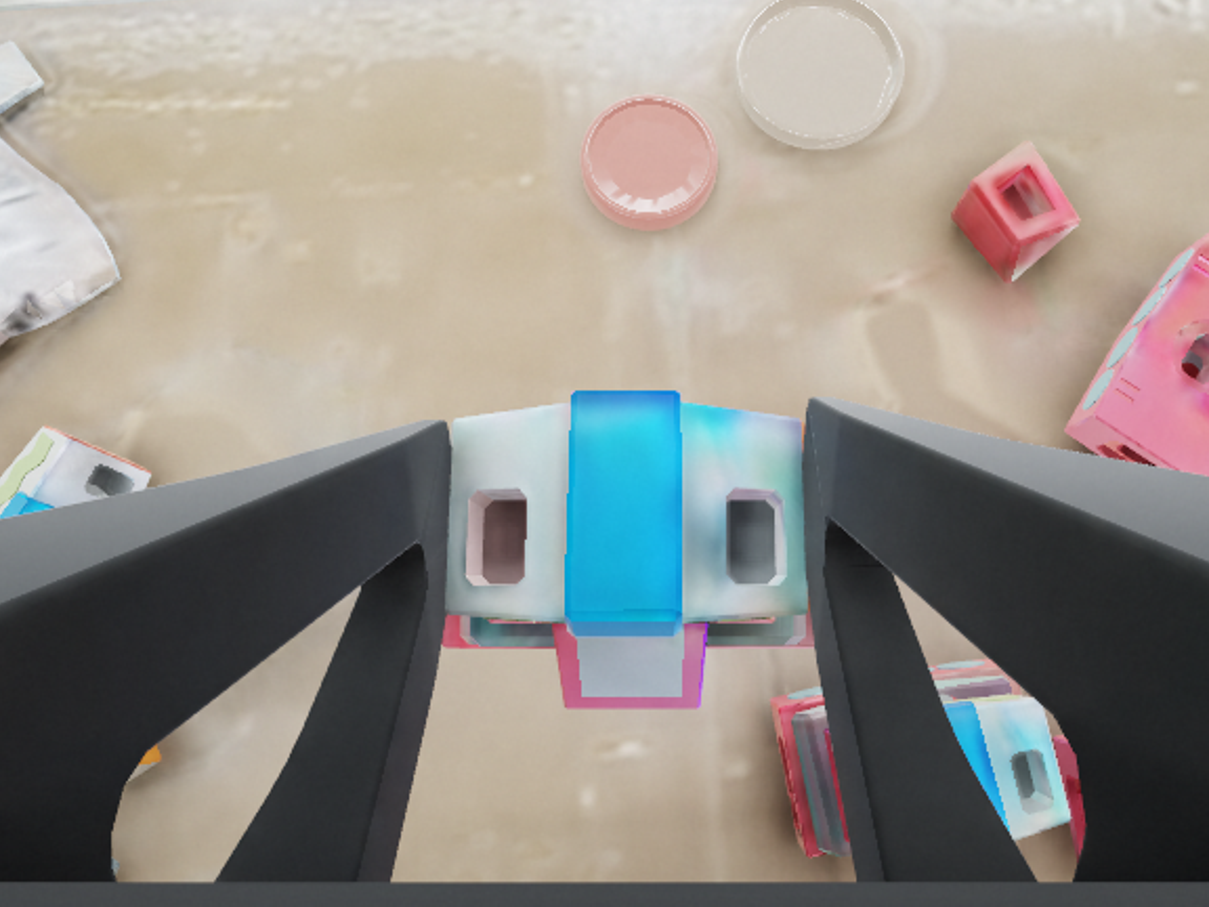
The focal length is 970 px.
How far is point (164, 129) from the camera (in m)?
0.23
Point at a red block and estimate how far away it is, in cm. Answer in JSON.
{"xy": [1189, 381], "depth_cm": 19.3}
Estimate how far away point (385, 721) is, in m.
0.08
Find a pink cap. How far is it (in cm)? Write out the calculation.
Position in the image: (651, 181)
Opposite edges: (579, 162), (717, 162)
Span in the image = 717 − 579 = 138 px
Real span ≈ 3.2 cm
Depth = focal length × real span / span in the image = 970 × 3.2 / 138 = 22.5 cm
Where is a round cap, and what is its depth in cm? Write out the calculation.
Position in the image: (846, 70)
Opposite edges: (734, 68), (904, 68)
Span in the image = 904 − 734 = 170 px
Real span ≈ 4.0 cm
Depth = focal length × real span / span in the image = 970 × 4.0 / 170 = 22.8 cm
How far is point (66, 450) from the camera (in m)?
0.20
